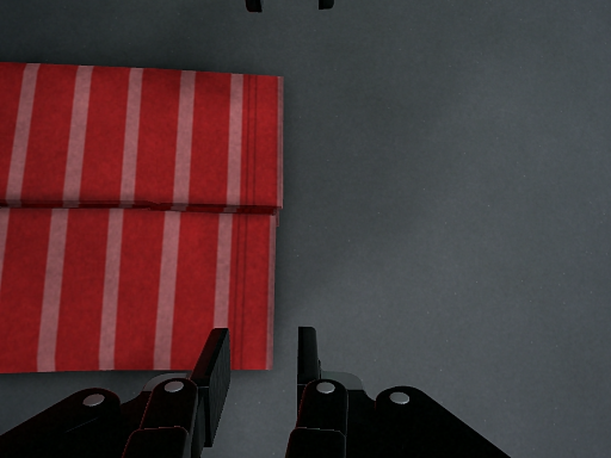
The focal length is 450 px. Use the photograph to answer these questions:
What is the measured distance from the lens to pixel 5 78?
0.231 metres

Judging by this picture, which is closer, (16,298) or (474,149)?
(16,298)

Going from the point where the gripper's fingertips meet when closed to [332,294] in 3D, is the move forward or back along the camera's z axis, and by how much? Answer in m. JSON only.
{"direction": "forward", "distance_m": 0.071}

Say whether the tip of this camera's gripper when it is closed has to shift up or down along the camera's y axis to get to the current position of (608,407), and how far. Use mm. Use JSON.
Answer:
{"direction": "down", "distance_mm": 50}

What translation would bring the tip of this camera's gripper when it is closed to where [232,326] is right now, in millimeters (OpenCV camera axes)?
(-20, 2, 52)

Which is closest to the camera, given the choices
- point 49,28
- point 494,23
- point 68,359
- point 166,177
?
point 68,359

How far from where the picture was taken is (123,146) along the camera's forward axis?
22.9cm

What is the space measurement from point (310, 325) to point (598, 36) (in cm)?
26.4

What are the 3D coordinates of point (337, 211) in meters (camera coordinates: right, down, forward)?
(0.017, -0.009, 0.246)

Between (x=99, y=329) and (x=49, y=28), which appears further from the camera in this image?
(x=49, y=28)

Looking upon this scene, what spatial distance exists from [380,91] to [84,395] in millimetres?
219

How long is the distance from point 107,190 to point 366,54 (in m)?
0.166

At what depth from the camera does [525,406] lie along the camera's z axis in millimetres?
236

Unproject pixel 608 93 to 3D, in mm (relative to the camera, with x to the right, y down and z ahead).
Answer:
(191, -85, 286)

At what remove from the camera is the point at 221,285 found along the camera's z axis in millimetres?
221

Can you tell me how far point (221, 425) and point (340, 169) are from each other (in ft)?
0.473

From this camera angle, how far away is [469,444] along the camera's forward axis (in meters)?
0.096

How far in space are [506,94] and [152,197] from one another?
216 mm

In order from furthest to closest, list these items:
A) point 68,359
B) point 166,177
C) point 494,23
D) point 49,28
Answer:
1. point 494,23
2. point 49,28
3. point 166,177
4. point 68,359

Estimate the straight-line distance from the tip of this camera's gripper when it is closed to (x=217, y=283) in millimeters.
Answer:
65

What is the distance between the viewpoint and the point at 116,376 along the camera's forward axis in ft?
0.704

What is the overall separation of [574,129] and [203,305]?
242 millimetres

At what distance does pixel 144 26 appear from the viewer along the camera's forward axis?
257mm

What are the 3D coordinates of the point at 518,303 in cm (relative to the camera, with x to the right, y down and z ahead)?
(11.6, 4.1, 24.8)

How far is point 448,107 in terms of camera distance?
26.9 centimetres

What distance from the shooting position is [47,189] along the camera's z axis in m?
0.219

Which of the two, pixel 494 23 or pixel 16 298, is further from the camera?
pixel 494 23
